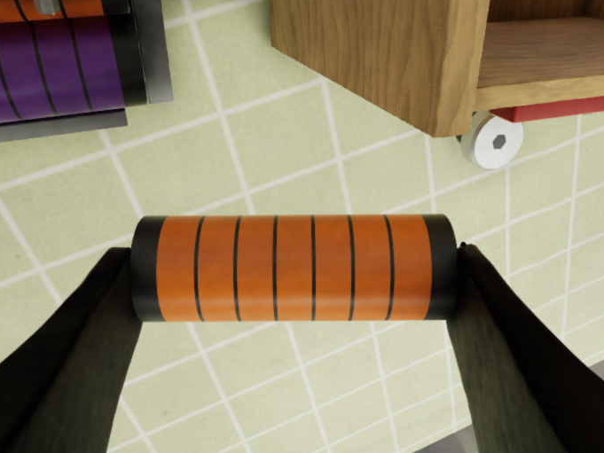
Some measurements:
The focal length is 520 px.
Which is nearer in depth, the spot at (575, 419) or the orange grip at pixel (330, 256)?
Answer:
spot at (575, 419)
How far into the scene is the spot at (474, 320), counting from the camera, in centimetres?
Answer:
12.1
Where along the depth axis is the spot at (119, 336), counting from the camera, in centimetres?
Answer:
12.8
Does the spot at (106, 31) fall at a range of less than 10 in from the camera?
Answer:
yes
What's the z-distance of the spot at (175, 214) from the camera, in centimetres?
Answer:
23.0
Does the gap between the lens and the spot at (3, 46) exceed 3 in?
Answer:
yes
